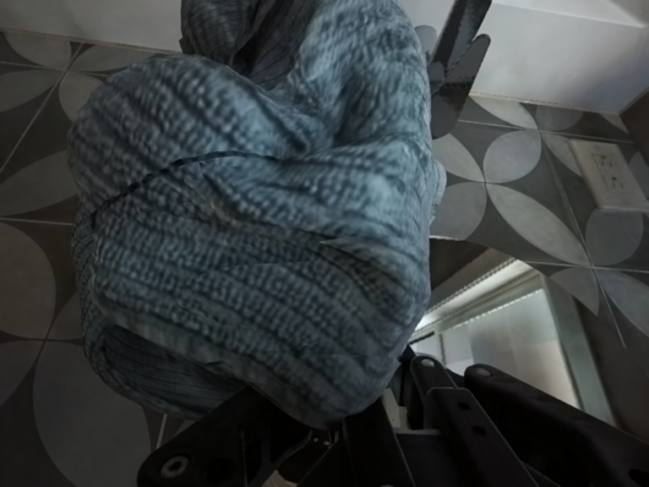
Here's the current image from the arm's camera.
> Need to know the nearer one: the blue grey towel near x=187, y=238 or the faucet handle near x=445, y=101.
the blue grey towel
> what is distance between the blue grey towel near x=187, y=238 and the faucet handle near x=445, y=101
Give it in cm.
33 cm
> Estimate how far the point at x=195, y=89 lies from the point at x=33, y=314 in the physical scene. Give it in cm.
32 cm
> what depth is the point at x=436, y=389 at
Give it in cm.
9 cm
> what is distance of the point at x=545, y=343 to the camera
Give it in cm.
30 cm
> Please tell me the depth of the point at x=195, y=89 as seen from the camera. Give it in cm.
7 cm
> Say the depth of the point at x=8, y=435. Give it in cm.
23 cm
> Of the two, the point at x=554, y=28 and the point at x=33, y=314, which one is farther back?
the point at x=554, y=28
